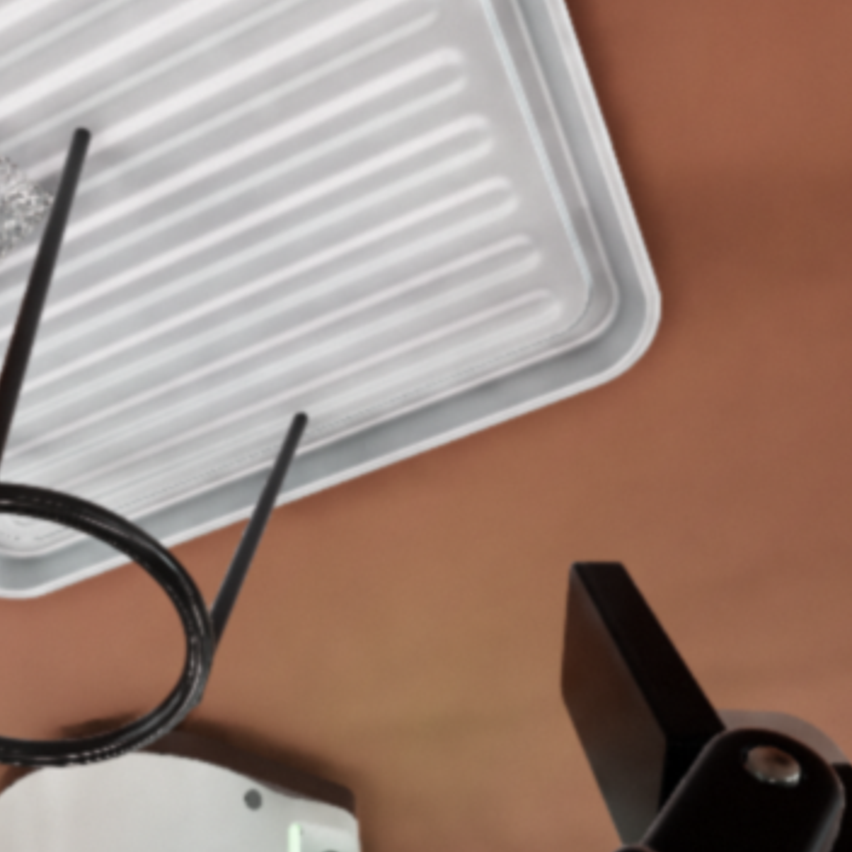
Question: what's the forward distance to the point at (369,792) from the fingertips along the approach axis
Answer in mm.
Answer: 222mm.

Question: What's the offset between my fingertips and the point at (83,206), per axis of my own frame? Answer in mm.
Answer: 58mm to the left; 31mm up; 154mm forward.

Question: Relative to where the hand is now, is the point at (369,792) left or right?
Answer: Right.

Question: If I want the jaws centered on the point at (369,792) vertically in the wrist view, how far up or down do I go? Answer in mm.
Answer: 243mm down.

